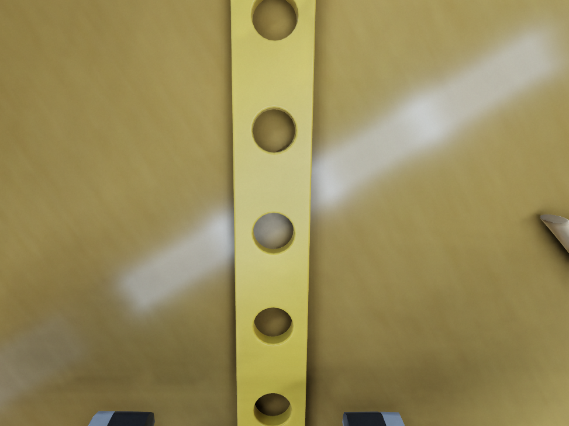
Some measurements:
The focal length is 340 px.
Q: Is pixel 147,306 rightward of where the gripper currently is?
A: No
Q: Compared with the jaws, is pixel 369,7 on the left or the right?
A: Right
Q: How far ahead, along the approach direction, is pixel 147,306 from the gripper fingers, in centimetres?
A: Around 2 centimetres
Q: What forward distance along the gripper's pointing direction separates the fingertips from pixel 369,7, in centimetres?
A: Around 3 centimetres
